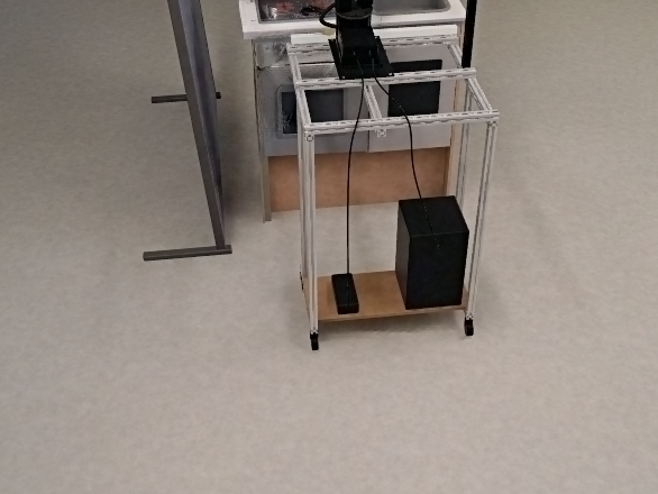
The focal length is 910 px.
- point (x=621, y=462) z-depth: 2.23 m
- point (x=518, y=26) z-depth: 4.19 m
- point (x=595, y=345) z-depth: 2.55 m
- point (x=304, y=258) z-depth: 2.62 m
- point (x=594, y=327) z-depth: 2.61 m
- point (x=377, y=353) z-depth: 2.53 m
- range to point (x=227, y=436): 2.30 m
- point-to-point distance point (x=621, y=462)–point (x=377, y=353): 0.69 m
